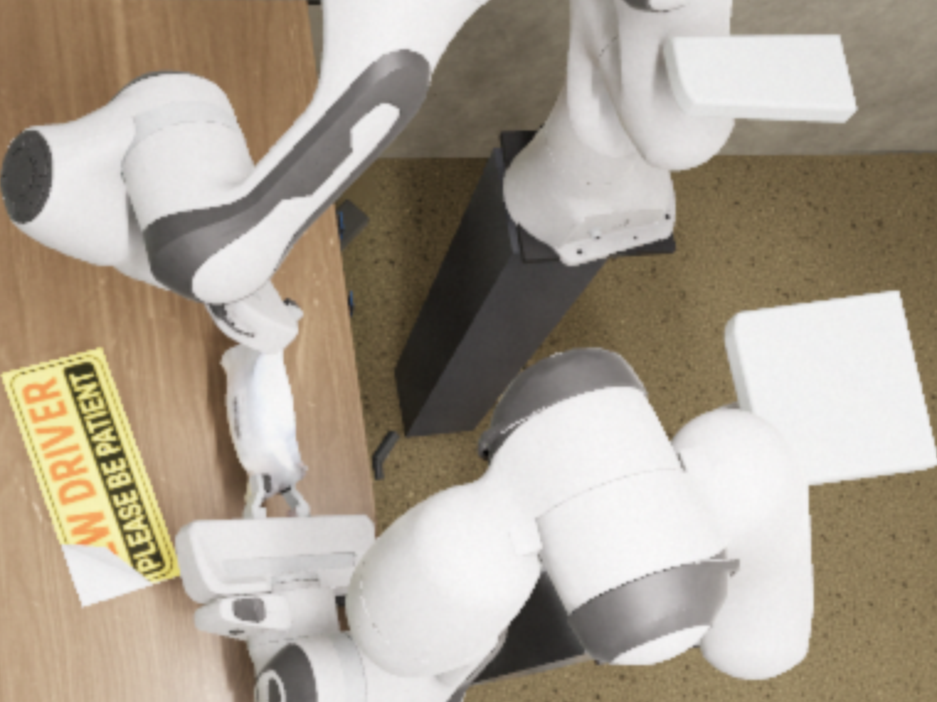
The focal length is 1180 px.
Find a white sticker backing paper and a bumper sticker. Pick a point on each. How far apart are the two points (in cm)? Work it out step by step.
White sticker backing paper: pixel (85, 572), depth ≈ 124.3 cm
Bumper sticker: pixel (55, 405), depth ≈ 126.5 cm
Offset in the image plane ≈ 18.4 cm
Depth offset = 126.5 - 124.3 = 2.2 cm
Distance = √(offset in the image plane² + depth offset²) = √(18.4² + 2.2²) = 18.5 cm
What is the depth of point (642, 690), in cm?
234.9
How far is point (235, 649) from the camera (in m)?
1.27
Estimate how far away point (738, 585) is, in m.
0.96
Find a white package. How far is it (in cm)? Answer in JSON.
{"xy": [250, 380], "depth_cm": 115.0}
